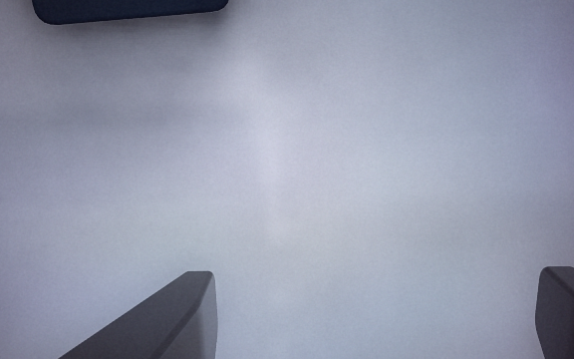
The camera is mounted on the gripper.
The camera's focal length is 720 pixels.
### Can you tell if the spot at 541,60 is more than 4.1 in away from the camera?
Yep.

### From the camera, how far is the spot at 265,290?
The spot at 265,290 is at a depth of 0.152 m.

